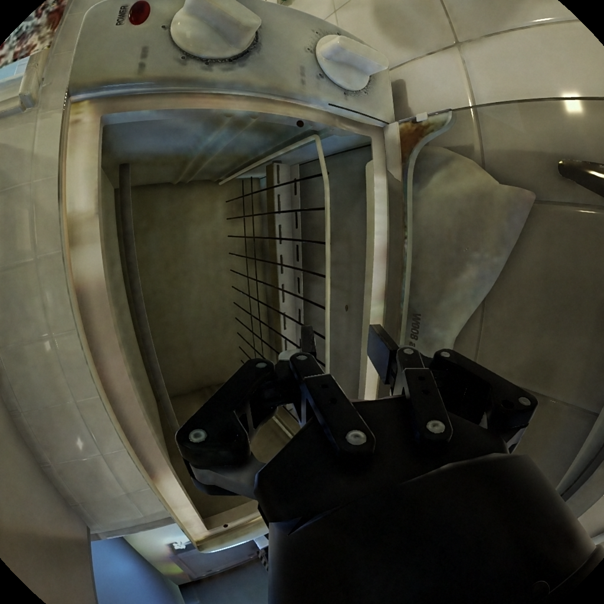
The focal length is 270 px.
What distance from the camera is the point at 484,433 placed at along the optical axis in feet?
0.23

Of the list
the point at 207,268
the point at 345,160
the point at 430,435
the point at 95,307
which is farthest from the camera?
the point at 207,268

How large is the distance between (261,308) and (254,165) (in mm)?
198

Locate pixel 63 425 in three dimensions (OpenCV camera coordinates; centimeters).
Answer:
(-38.6, 20.0, 29.0)

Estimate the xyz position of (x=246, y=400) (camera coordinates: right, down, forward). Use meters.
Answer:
(-0.021, 0.037, 0.098)

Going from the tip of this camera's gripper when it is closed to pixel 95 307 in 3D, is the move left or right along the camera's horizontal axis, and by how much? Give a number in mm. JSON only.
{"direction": "left", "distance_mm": 110}

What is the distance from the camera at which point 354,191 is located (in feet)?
0.63

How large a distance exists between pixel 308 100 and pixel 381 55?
5.3cm

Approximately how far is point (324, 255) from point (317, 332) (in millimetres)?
83

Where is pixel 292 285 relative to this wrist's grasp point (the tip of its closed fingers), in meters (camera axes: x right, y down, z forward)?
(-0.034, -0.039, 0.088)

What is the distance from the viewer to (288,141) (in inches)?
6.35

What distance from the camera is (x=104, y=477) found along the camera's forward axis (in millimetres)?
332

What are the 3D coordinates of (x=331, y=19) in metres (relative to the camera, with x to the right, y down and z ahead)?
(0.030, -0.287, 0.169)

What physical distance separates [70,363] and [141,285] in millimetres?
200

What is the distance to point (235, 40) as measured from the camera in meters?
0.07

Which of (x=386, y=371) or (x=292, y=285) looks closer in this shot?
(x=386, y=371)

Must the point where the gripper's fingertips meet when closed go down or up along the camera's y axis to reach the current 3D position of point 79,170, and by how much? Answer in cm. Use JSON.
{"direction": "up", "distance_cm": 7.5}

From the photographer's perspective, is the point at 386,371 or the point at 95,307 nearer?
the point at 95,307

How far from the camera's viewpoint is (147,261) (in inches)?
10.43

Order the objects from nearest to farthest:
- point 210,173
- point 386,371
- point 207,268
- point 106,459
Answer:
point 386,371 < point 210,173 < point 207,268 < point 106,459

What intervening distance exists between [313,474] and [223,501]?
17.8cm

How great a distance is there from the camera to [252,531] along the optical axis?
0.524 ft

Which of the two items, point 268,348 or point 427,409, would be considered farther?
point 268,348

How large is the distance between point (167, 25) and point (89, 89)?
4.4 cm

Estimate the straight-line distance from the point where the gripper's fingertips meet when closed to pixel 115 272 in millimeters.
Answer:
191

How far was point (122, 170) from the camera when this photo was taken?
15.1cm

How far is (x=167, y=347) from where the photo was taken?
299mm
